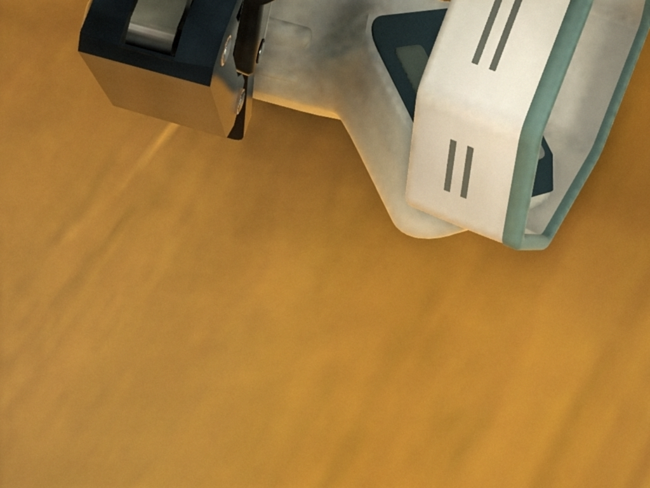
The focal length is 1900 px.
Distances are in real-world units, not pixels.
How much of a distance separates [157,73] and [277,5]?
0.089 m

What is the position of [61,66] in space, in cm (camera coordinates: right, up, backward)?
(-7.1, 4.8, -51.2)

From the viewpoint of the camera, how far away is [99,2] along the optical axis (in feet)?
1.188

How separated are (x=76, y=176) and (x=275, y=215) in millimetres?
53

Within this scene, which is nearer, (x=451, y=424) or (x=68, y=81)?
(x=451, y=424)

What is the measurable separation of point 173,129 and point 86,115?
2.3cm

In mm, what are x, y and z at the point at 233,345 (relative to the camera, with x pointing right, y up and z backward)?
(-23, -26, -479)

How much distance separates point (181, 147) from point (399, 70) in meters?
0.088

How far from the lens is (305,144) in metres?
0.505

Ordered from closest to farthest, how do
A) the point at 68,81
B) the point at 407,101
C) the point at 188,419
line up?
the point at 407,101
the point at 188,419
the point at 68,81

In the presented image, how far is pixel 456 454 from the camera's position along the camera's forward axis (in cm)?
46.9

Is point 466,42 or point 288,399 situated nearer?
point 466,42

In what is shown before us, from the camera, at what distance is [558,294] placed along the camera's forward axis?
1.606 ft

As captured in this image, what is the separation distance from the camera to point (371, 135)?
0.438 meters

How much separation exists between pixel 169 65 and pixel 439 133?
71 mm

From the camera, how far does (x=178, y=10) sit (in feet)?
1.190

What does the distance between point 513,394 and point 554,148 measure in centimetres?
6.2

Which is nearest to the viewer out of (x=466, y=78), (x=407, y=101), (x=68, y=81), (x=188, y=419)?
(x=466, y=78)

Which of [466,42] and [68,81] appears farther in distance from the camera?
[68,81]

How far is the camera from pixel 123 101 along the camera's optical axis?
0.407 m

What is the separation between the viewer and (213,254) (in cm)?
49.0

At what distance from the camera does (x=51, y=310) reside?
48.1cm

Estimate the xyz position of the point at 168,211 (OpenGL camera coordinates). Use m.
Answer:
(-0.041, 0.009, -0.495)
